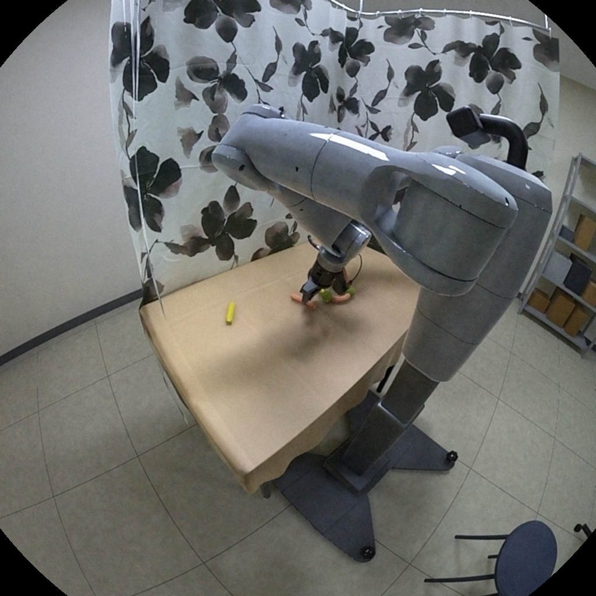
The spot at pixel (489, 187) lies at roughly 15.6 cm from the camera.
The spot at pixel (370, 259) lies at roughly 106.7 cm from the camera.
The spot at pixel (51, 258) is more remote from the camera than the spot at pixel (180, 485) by 35.2 cm.
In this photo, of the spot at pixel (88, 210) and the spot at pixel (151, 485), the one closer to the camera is the spot at pixel (151, 485).
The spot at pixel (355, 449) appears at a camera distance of 81.3 cm.
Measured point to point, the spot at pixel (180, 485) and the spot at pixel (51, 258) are 167.7 cm apart.
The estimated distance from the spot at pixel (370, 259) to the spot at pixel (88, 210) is 181.3 cm.
